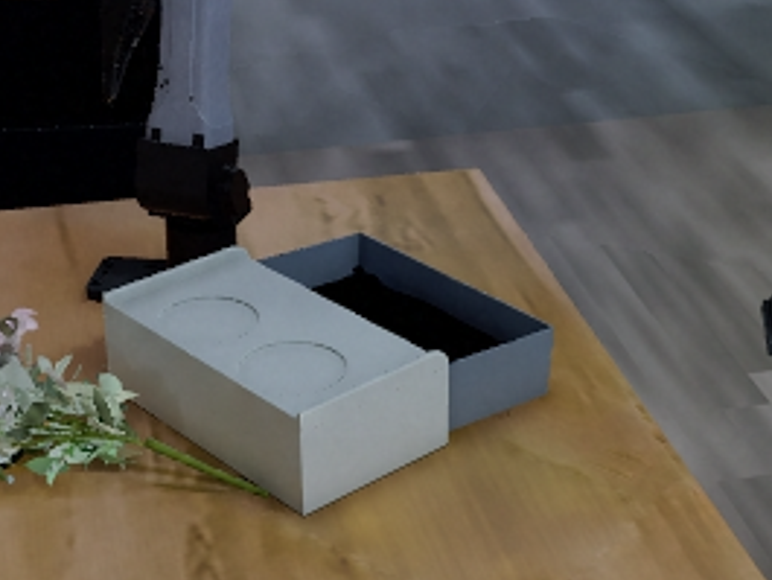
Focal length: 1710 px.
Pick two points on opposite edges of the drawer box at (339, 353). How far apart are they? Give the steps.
Real size ~ 28.6 cm
Edge pixels: (160, 421), (491, 296)
Size in the image = sqrt((491 - 160)**2 + (421 - 296)**2) = 354 px
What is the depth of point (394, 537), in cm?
118.2
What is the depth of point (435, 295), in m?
1.433
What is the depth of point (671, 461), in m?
1.267
